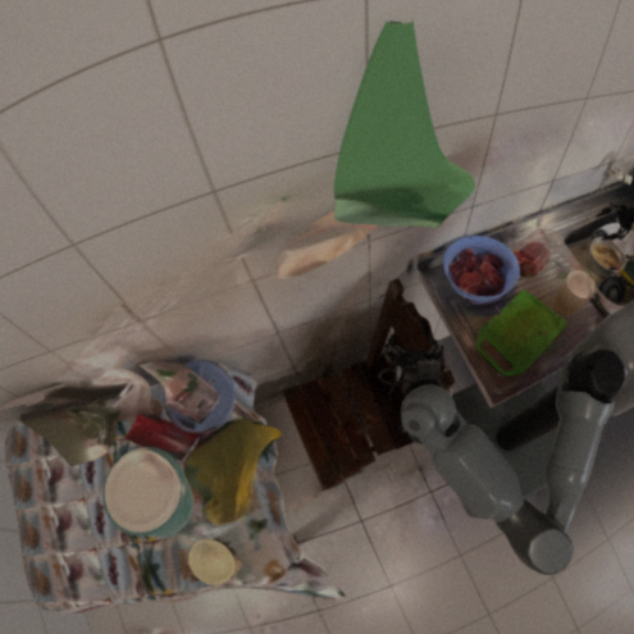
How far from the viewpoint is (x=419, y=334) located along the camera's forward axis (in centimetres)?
112.5

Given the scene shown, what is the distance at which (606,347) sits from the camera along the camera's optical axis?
0.654 meters

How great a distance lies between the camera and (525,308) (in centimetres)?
120.8

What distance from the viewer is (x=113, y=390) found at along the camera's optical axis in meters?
1.265

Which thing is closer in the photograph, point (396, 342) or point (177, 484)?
point (177, 484)

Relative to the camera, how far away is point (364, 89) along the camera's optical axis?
669mm

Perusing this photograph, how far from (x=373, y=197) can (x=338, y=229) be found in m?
0.128

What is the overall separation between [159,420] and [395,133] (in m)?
1.111

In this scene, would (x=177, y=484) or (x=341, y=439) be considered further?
(x=341, y=439)

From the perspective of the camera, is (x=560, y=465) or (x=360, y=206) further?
(x=360, y=206)

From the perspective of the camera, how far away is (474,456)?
0.632 meters

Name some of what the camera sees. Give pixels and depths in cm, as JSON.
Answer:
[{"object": "green tub", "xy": [178, 516], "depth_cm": 104.3}, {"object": "yellow plastic bag", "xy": [229, 495], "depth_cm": 114.5}, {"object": "blue bowl", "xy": [226, 391], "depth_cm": 134.1}]

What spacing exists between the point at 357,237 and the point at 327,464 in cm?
97.1

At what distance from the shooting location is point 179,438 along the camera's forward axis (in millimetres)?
1245

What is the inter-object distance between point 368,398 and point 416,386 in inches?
35.36

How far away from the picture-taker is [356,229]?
0.888 metres

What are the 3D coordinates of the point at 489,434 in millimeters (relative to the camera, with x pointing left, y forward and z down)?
(-733, 1628, 538)

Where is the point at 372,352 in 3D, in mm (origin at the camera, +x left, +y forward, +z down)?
(-210, 1563, 140)
